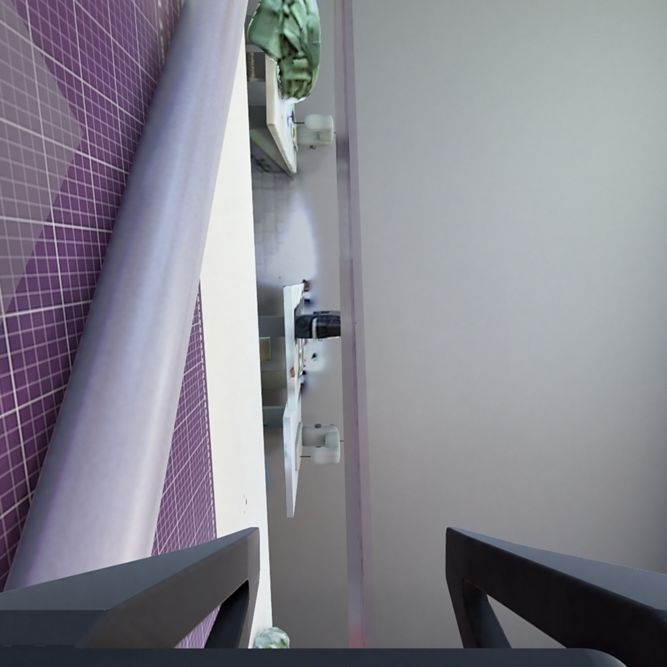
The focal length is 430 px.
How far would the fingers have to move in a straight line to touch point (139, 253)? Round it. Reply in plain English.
From the fingertips, the distance to point (139, 253) comes to 25 centimetres.
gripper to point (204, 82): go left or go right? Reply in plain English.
In this image, point (204, 82) sits on the gripper's left.
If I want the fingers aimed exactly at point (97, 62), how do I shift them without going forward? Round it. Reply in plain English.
The alignment correction needed for point (97, 62) in the tool frame is 18 centimetres to the left and 25 centimetres up.
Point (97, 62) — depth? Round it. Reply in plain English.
Point (97, 62) lies at roughly 31 centimetres from the camera.
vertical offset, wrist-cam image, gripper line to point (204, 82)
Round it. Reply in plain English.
In tool coordinates, the vertical delta from the gripper's pointing axis to point (204, 82) is 28 centimetres up.
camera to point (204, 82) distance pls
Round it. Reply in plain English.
From where the picture was taken, point (204, 82) is about 40 centimetres away.
